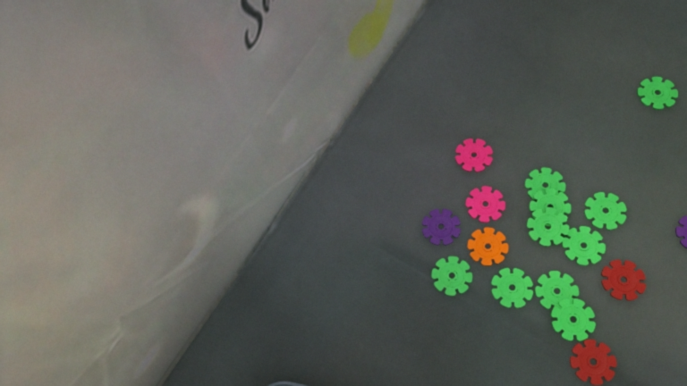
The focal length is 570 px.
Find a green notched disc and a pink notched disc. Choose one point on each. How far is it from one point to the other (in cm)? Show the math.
Green notched disc: at (585, 252), depth ≈ 44.8 cm
Pink notched disc: at (471, 147), depth ≈ 49.6 cm
Offset across the image ≈ 11.7 cm
Depth offset = 49.6 − 44.8 = 4.8 cm
Total distance = √(offset across the image² + depth offset²) = √(11.7² + 4.8²) = 12.6 cm
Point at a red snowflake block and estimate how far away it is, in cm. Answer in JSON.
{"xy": [633, 277], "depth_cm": 43.5}
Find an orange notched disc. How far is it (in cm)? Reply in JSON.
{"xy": [480, 252], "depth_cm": 46.0}
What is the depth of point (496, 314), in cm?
44.2
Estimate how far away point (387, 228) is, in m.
0.481
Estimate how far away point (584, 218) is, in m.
0.460
